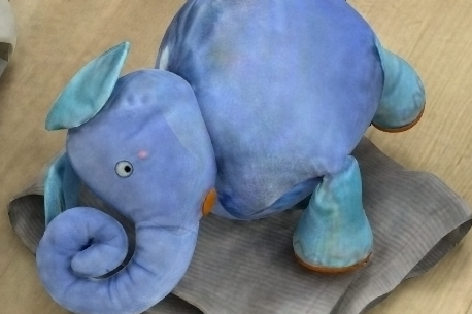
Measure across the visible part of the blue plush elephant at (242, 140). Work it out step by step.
Physical span ~ 24.9 cm
Opposite edges: (44, 183), (425, 101)
Apparent span = sqrt((425 - 44)**2 + (183 - 101)**2) = 390 px
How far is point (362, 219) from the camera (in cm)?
86.0
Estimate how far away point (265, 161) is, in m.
0.829
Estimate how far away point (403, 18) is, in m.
1.049
